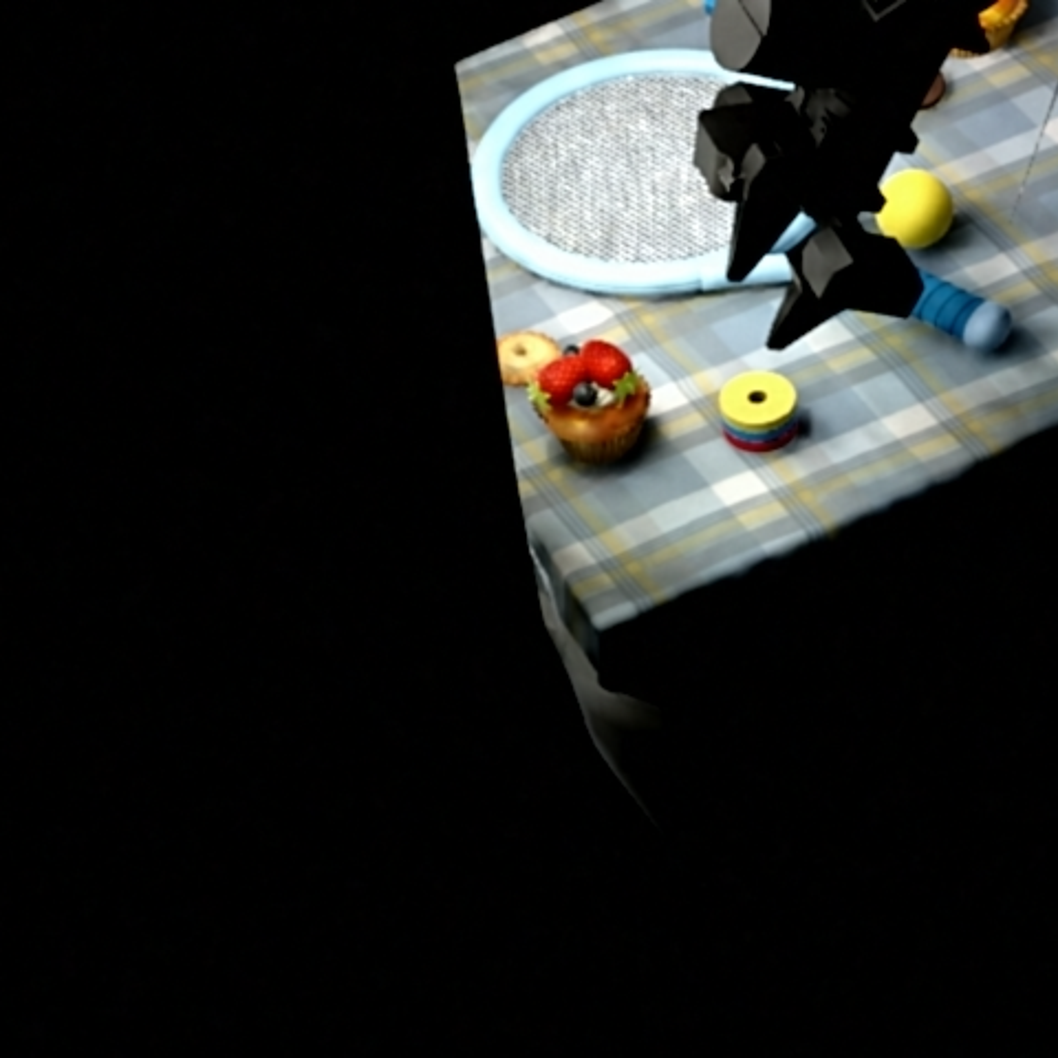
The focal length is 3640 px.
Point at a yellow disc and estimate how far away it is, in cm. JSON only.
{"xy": [737, 417], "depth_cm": 209.8}
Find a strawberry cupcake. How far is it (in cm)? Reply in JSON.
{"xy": [591, 408], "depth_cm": 208.4}
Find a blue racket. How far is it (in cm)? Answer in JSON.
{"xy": [505, 221], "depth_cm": 224.9}
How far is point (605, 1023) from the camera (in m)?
2.77
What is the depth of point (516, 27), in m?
2.95
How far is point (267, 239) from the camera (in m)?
1.74
